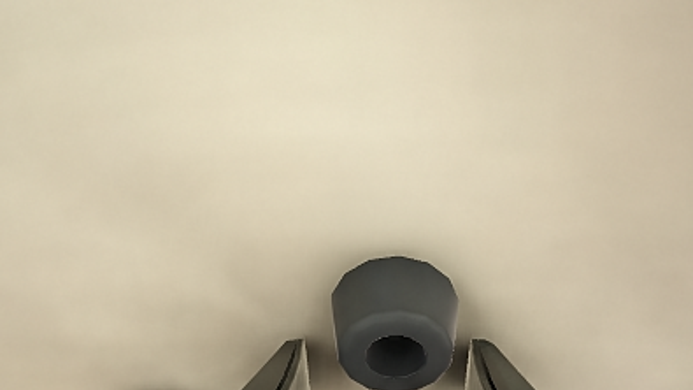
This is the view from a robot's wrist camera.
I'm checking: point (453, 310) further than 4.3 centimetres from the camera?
Yes
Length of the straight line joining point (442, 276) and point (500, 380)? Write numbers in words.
Two centimetres
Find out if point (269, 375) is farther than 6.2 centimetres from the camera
Yes
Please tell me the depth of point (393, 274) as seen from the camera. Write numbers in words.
Eight centimetres
